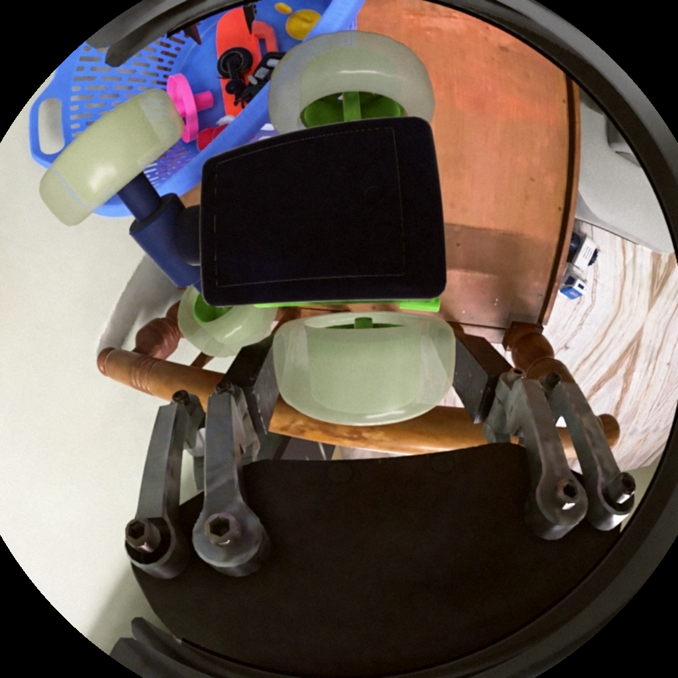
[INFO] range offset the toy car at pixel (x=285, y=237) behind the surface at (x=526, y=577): 0.066 m
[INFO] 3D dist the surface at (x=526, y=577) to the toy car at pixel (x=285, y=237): 0.107 m
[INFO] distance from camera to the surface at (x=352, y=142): 0.075 m
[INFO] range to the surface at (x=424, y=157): 0.072 m
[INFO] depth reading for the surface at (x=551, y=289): 0.372 m
